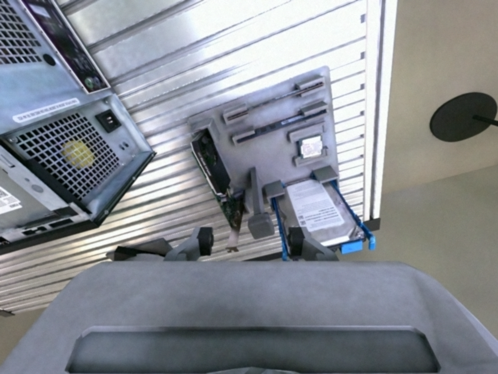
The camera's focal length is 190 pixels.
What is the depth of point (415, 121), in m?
1.144
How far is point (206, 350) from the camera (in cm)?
7.8
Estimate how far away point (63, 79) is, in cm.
20.3
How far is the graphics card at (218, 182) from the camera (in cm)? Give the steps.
Actual size: about 16.8 cm
Edges: (201, 132), (238, 236)
Apparent size = sqrt((238 - 201)^2 + (236 - 132)^2) = 110 px
Depth = focal length * actual size / apparent size = 190 * 16.8 / 110 = 29.0 cm
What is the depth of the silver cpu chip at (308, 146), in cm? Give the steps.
Actual size: about 3.7 cm
Edges: (299, 149), (322, 143)
Apparent size = sqrt((322 - 299)^2 + (149 - 143)^2) = 24 px
Depth = focal length * actual size / apparent size = 190 * 3.7 / 24 = 29.3 cm
